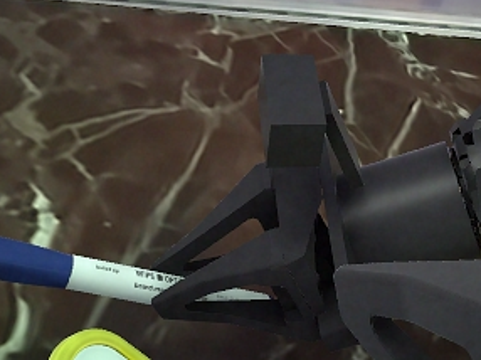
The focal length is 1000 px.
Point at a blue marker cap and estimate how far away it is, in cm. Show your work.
Position in the image: (24, 261)
Edge pixels: (21, 284), (29, 244)
Size in pixels = √((29 - 21)² + (284 - 244)²) = 41 px
Physical size ≈ 1.8 cm
Distance = focal length · physical size / size in pixels = 1000 · 1.8 / 41 = 43.9 cm
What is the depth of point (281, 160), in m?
0.400
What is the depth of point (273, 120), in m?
0.388
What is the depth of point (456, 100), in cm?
71.4
